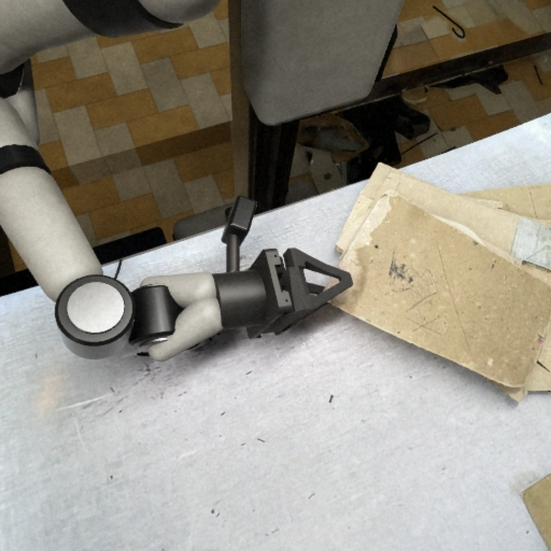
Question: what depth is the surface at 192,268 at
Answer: 56.2 centimetres

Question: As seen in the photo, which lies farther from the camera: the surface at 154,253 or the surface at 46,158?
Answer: the surface at 46,158

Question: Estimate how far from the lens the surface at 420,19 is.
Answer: 181.5 centimetres

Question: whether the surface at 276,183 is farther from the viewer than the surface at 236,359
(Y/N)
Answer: Y

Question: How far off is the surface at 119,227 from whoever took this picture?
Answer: 155.7 centimetres

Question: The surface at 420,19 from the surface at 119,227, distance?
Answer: 144.4 centimetres

